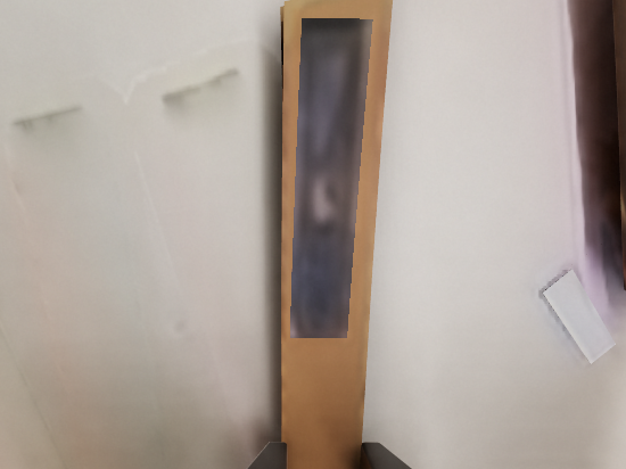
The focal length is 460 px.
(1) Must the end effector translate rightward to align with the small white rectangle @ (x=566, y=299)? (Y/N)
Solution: Y
